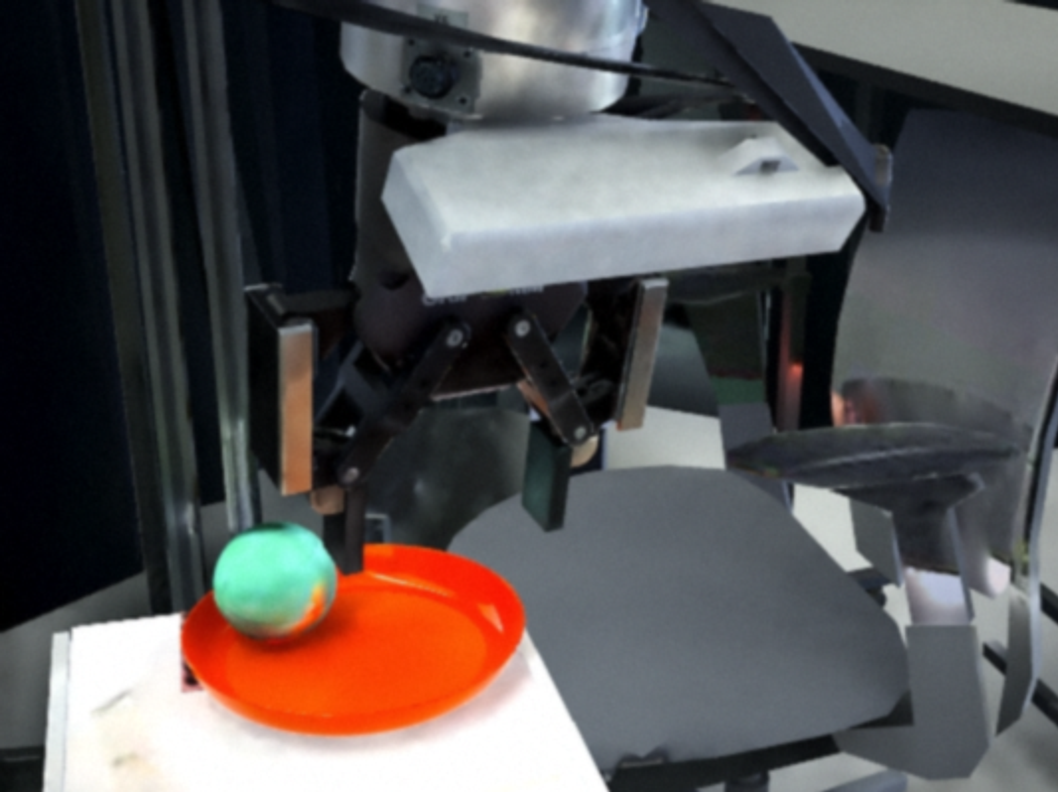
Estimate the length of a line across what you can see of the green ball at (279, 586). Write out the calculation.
Physical size ~ 6.6 cm
Edges: (232, 539), (317, 623)
Size in pixels = sqrt((317 - 232)**2 + (623 - 539)**2) = 120 px
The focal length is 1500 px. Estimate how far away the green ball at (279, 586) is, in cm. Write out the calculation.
Depth = focal length * physical size / size in pixels = 1500 * 6.6 / 120 = 82.5 cm
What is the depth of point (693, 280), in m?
1.94
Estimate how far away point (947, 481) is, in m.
1.43
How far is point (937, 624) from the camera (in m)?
1.49
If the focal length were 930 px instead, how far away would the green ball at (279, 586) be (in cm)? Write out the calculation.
Depth = focal length * physical size / size in pixels = 930 * 6.6 / 120 = 51.1 cm
